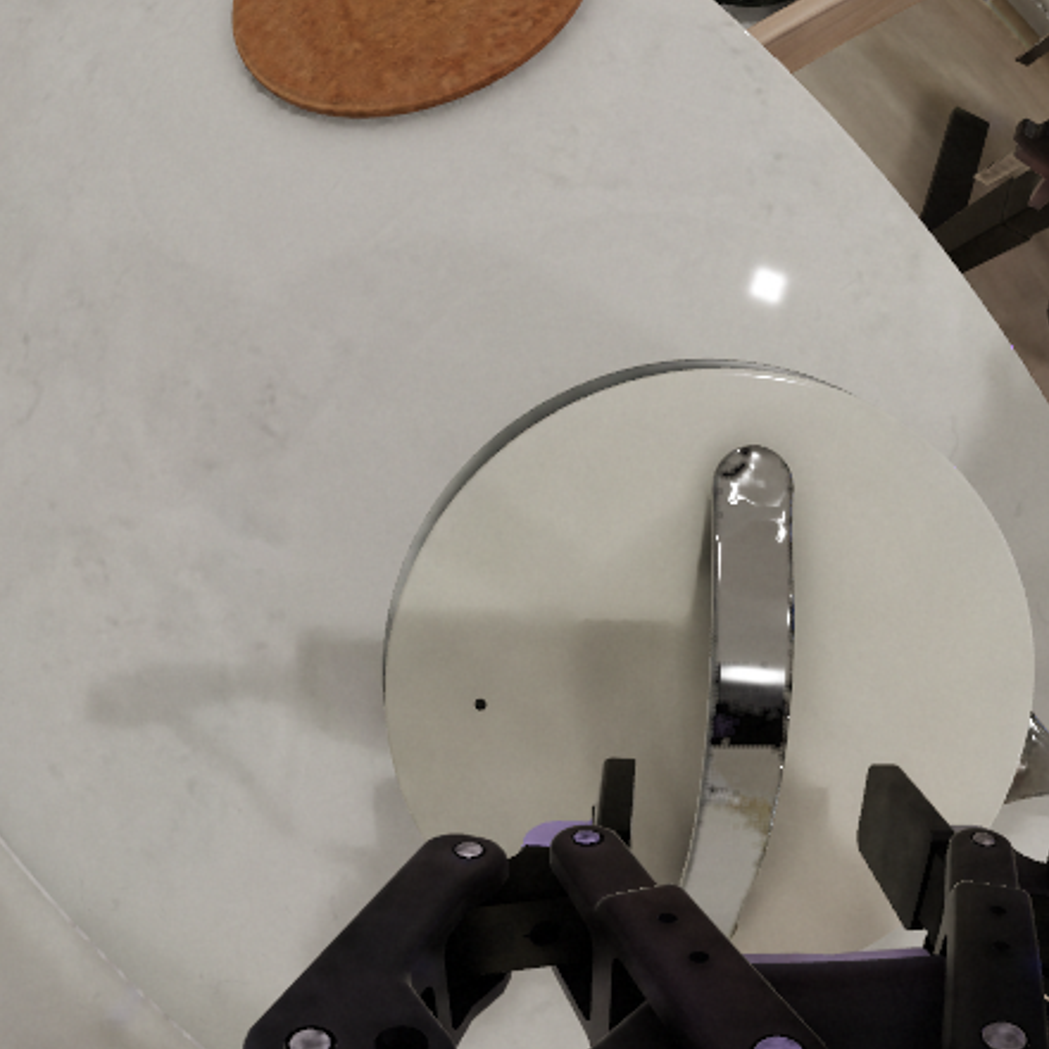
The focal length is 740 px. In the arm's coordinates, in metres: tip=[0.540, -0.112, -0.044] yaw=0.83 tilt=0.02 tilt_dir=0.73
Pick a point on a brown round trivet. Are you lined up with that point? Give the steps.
Brown round trivet: pixel (396, 5)
Where the gripper would land: (737, 751)
Error right in the image ≈ -0.145 m
Error up in the image ≈ 0.293 m
Image right, in the arm's axes = (cos(yaw), sin(yaw)) = (cos(0.83), sin(0.83)) = (0.675, 0.738)
Image up, in the arm's axes = (-sin(yaw), cos(yaw)) = (-0.738, 0.675)
Move = error right × image right + error up × image up = -0.145 × (0.675, 0.738) + 0.293 × (-0.738, 0.675) = (-0.314, 0.091) m
Target = tip + move = (0.540, -0.112) + (-0.314, 0.091) = (0.226, -0.021) m
Length of the move = √((-0.314)² + 0.091²) = 0.327 m
Lined up (within 0.02 m)? 0.327 ≥ 0.02, so no
